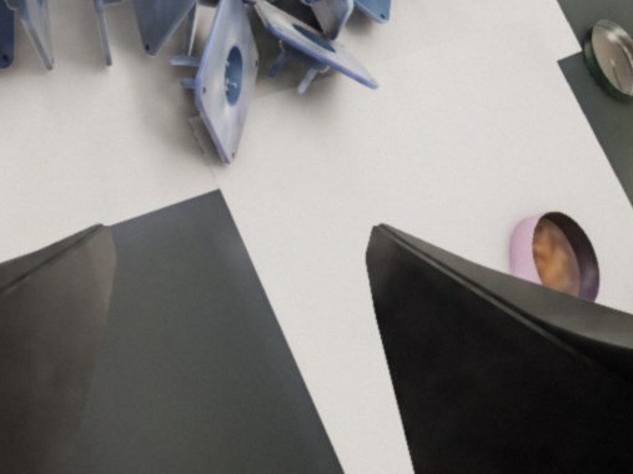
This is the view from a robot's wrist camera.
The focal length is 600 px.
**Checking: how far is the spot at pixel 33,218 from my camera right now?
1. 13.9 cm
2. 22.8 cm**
2

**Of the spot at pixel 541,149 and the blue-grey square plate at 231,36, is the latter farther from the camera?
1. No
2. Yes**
1

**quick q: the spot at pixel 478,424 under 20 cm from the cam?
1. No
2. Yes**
2

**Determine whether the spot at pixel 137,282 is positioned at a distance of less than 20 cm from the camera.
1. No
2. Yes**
1

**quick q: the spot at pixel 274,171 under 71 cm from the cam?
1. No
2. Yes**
2

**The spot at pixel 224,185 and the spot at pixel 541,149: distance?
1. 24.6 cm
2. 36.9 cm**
1

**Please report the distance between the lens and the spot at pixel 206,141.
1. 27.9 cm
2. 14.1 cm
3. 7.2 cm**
1

